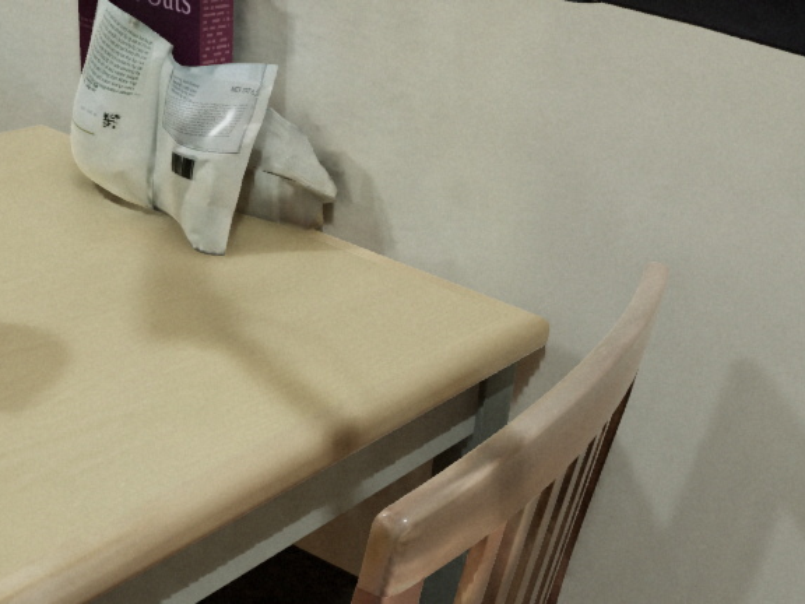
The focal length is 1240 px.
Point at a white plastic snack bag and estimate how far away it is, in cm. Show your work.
Pixel: (194, 116)
Endpoints: (176, 220), (221, 64)
Span in the image = sqrt((221 - 176)^2 + (220 - 64)^2) = 162 px
Actual span: about 16.5 cm
Depth = focal length * actual span / span in the image = 1240 * 16.5 / 162 = 126.3 cm
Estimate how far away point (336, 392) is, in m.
0.989
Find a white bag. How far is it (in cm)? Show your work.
Pixel: (105, 90)
Endpoints: (109, 191), (130, 15)
Span in the image = sqrt((130 - 109)^2 + (191 - 15)^2) = 177 px
Actual span: about 18.4 cm
Depth = focal length * actual span / span in the image = 1240 * 18.4 / 177 = 128.9 cm
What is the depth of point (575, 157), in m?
1.124
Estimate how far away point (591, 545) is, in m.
1.242
